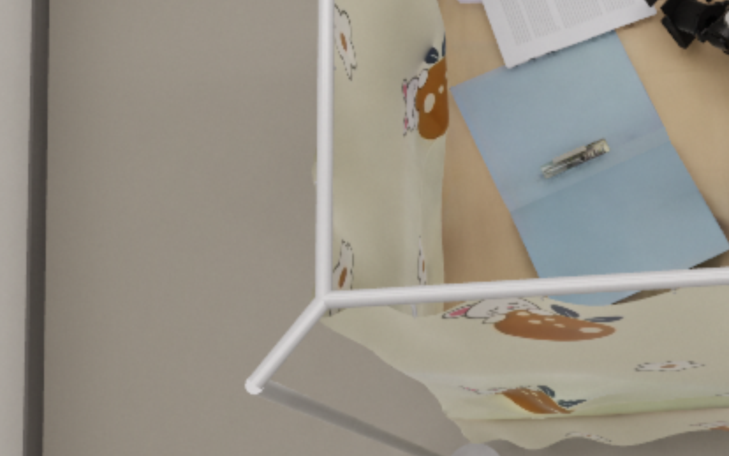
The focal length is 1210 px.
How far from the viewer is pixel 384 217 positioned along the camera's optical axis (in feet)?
5.193

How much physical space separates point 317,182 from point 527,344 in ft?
1.088

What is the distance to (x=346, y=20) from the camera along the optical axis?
1443 mm

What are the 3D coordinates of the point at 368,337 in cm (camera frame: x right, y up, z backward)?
(0.6, -12.2, -138.2)

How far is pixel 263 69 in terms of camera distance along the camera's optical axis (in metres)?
3.172

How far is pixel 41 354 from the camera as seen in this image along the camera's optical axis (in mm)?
3089

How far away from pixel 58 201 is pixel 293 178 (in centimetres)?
61.5

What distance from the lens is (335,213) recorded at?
1353 mm

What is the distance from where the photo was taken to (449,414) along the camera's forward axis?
207.0cm

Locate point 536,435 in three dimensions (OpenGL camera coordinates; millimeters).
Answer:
(327, -394, -2304)

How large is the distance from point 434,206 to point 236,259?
120.6 centimetres

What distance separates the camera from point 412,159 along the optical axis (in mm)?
1779

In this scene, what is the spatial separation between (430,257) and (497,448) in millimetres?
966

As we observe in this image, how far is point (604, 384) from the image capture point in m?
1.653
